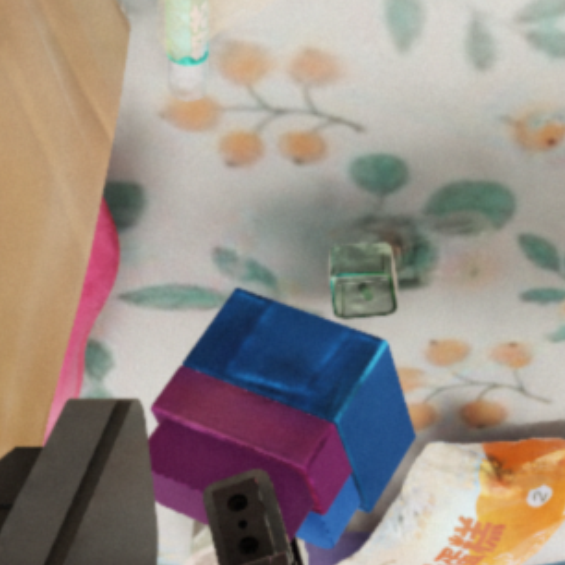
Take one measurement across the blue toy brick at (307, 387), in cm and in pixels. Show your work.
Actual span ~ 8.9 cm
Edges: (243, 290), (380, 498)
Span in pixels = sqrt((380 - 243)**2 + (498 - 290)**2) = 249 px
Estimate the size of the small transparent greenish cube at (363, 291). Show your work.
Actual span ~ 2.9 cm
Edges: (360, 244), (365, 317)
Span in pixels = sqrt((365 - 360)**2 + (317 - 244)**2) = 73 px
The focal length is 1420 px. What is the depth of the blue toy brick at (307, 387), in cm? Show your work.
Distance = focal length * actual span / span in pixels = 1420 * 8.9 / 249 = 50.8 cm
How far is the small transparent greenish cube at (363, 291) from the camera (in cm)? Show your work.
Distance = focal length * actual span / span in pixels = 1420 * 2.9 / 73 = 56.4 cm
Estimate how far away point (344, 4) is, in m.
0.473
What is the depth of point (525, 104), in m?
0.508
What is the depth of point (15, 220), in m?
0.345
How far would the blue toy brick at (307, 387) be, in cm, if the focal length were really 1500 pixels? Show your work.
Distance = focal length * actual span / span in pixels = 1500 * 8.9 / 249 = 53.6 cm
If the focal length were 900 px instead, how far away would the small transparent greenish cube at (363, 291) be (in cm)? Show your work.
Distance = focal length * actual span / span in pixels = 900 * 2.9 / 73 = 35.8 cm
